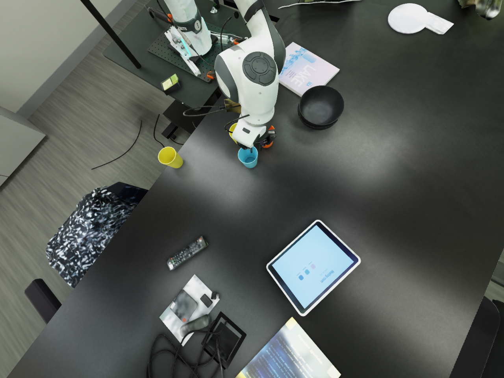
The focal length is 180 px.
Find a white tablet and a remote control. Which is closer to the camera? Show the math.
White tablet: pixel (320, 248), depth: about 62.5 cm
Remote control: pixel (176, 262), depth: about 70.1 cm
Compare the depths: 62.5 < 70.1
Answer: white tablet
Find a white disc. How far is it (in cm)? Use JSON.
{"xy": [418, 19], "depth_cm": 84.9}
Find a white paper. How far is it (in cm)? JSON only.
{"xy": [195, 288], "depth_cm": 69.0}
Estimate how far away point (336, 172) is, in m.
0.73
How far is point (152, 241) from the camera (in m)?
0.76
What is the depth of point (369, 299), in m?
0.61
